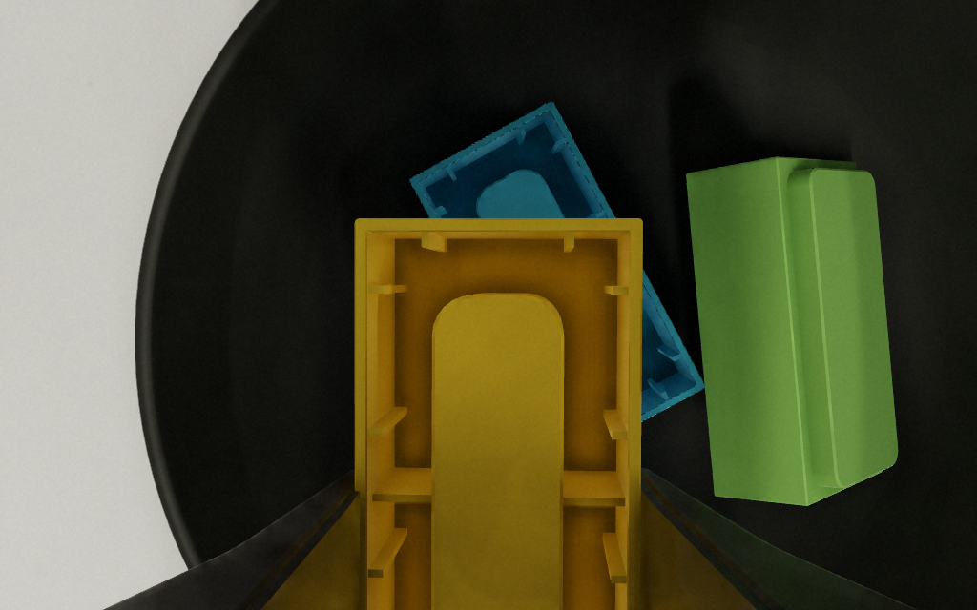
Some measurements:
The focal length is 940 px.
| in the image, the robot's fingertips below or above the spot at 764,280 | Below |
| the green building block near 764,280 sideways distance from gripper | Right: 2.0 inches |
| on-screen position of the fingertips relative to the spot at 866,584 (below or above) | Above |
